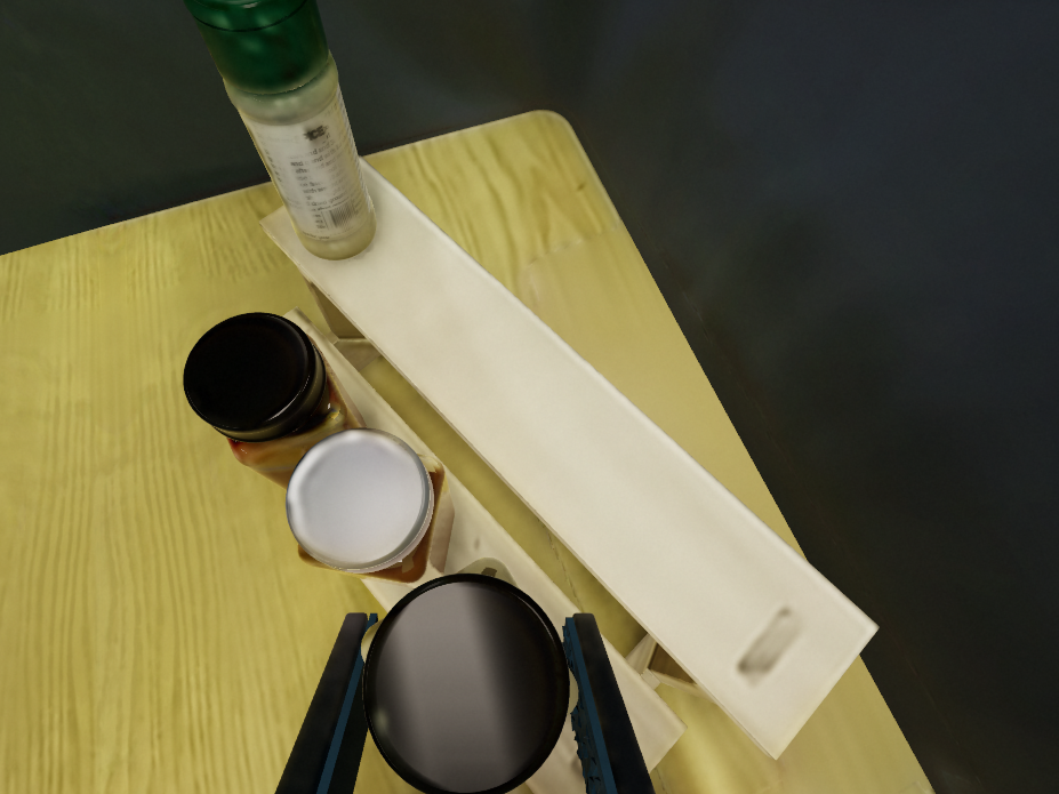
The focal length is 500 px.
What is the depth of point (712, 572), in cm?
17.9
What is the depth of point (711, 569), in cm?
17.9
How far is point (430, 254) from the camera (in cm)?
22.3
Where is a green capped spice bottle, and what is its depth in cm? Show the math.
Pixel: (319, 173)
Edges: (268, 173), (356, 150)
Apparent size = sqrt((356 - 268)^2 + (173 - 150)^2) = 91 px
Actual size ≈ 3.3 cm
Distance from the camera = focal length * actual size / apparent size = 500 * 3.3 / 91 = 18.1 cm
